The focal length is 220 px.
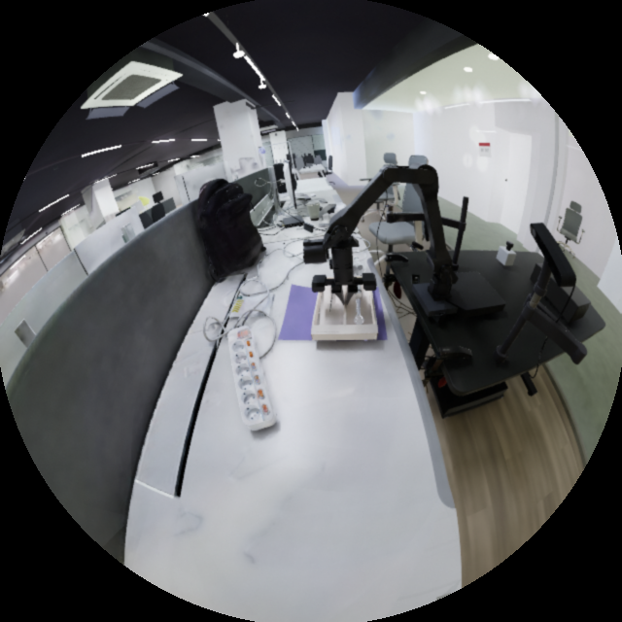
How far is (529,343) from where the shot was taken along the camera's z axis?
0.444m

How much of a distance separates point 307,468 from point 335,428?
0.359ft

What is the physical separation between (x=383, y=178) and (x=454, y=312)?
446 mm

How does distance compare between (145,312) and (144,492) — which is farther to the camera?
(145,312)

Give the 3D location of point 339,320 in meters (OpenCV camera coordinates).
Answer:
(0.085, 0.027, 0.644)

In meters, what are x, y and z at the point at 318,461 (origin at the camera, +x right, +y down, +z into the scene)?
(0.015, 0.306, 0.371)

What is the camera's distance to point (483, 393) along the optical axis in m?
0.918

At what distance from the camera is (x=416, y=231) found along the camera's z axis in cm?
162.0

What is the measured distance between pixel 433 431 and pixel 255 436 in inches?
15.83

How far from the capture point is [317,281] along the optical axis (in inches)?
24.51

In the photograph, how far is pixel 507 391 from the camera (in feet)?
3.155

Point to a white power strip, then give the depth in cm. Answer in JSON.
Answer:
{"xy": [250, 397], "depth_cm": 47.8}

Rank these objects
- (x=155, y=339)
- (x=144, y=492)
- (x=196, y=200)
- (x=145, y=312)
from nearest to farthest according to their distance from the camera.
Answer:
(x=144, y=492) → (x=145, y=312) → (x=155, y=339) → (x=196, y=200)

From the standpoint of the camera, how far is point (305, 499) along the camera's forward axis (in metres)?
0.310

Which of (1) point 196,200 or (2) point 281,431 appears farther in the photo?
(1) point 196,200

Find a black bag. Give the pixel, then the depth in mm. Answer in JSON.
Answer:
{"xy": [226, 256], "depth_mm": 941}

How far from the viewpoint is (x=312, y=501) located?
30.6cm

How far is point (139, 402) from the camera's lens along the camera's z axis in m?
0.441

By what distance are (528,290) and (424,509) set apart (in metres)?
0.952
